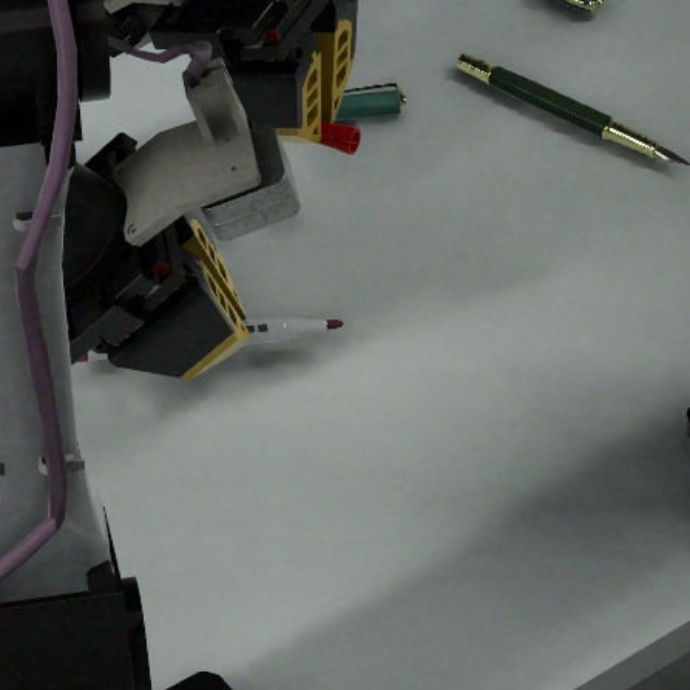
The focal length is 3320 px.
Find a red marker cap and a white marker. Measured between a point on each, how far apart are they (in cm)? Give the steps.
Red marker cap: pixel (340, 136), depth ≈ 163.4 cm
White marker: pixel (287, 326), depth ≈ 157.8 cm
Offset in the image plane ≈ 9.8 cm
Depth offset = 163.4 - 157.8 = 5.6 cm
Distance = √(offset in the image plane² + depth offset²) = √(9.8² + 5.6²) = 11.3 cm
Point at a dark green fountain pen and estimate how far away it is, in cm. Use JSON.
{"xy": [491, 74], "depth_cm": 171.3}
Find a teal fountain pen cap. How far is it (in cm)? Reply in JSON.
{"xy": [391, 102], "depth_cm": 169.9}
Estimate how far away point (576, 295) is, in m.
1.616
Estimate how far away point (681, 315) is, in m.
1.605
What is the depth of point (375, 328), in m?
1.604
